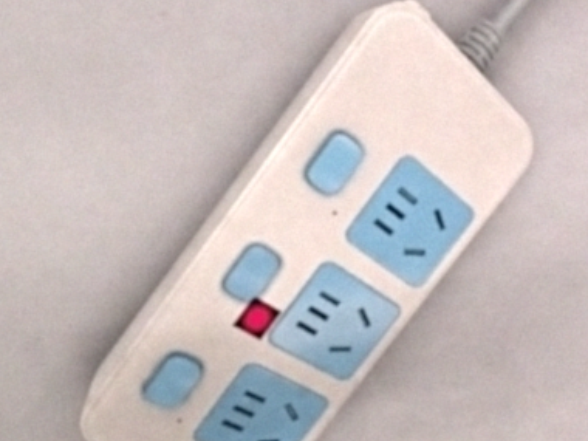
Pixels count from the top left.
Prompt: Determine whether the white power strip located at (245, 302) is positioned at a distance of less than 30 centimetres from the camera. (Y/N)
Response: Y

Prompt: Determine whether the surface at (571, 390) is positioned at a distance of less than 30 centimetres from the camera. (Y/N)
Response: Y

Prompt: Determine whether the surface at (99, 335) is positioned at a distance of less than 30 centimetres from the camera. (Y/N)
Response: Y

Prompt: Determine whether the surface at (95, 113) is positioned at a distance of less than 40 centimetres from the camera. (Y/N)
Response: Y

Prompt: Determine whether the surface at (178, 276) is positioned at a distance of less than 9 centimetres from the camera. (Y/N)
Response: N

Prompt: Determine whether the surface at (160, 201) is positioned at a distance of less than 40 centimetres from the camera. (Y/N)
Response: Y

